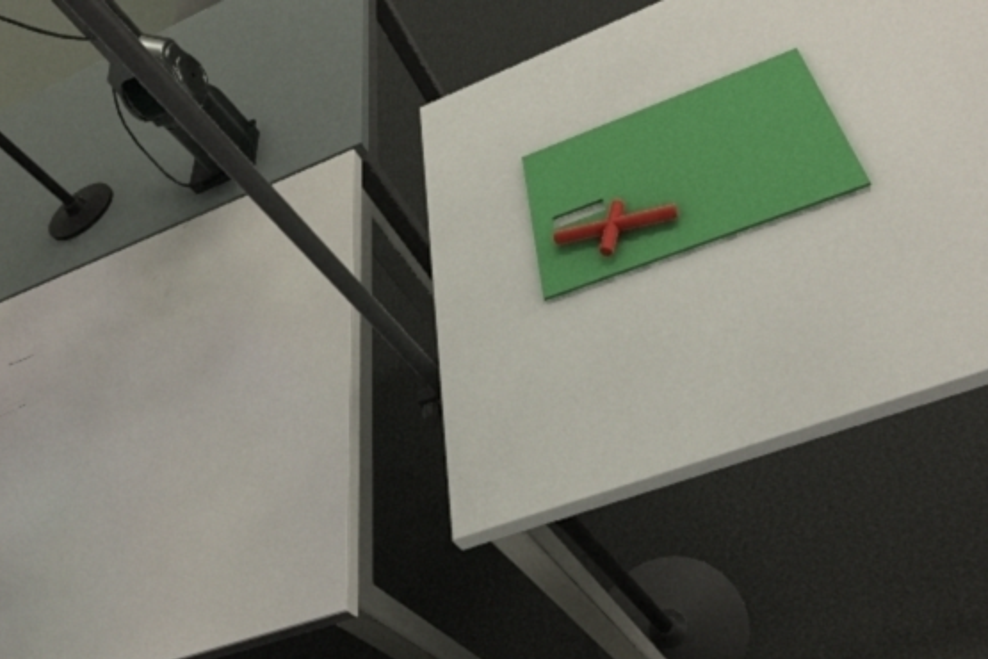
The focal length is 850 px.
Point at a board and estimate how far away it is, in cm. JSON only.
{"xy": [787, 155], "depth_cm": 77.4}
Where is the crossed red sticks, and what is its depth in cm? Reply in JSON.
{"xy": [568, 235], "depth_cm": 80.8}
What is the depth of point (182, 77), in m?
1.04
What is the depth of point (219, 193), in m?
1.15
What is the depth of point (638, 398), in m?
0.69
